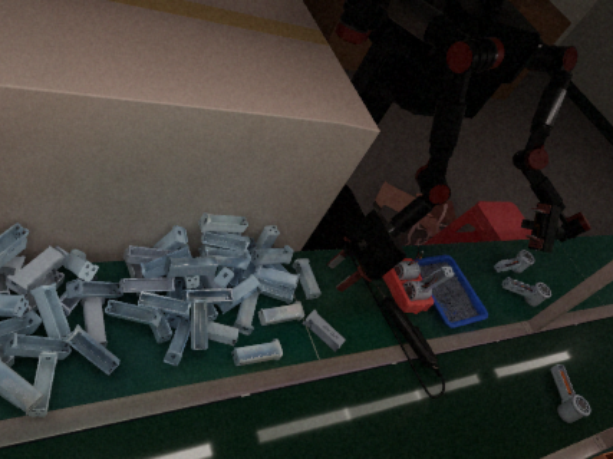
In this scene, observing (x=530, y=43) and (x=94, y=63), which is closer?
(x=94, y=63)

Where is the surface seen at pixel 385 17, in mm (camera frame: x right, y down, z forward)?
(185, -495, 1225)

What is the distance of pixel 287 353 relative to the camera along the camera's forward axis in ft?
3.789

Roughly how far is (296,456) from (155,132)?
26.00 inches

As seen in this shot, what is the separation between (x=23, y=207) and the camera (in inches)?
36.57

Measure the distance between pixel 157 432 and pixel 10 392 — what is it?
0.819 ft

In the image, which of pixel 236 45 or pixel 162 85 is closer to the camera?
pixel 162 85

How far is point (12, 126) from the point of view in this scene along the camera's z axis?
0.790 meters

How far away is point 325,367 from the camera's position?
1.170 m

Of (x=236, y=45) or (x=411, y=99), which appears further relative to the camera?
(x=411, y=99)

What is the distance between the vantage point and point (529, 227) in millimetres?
1541

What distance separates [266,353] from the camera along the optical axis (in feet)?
3.608

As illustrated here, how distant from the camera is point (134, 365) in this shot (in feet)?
3.274

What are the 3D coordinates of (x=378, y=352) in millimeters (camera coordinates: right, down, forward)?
(173, 295, 1262)

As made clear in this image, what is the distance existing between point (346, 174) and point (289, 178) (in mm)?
133

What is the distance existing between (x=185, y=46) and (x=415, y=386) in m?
0.902

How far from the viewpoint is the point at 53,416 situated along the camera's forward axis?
885 mm

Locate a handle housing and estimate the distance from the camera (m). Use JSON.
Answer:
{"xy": [216, 225], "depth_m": 1.126}
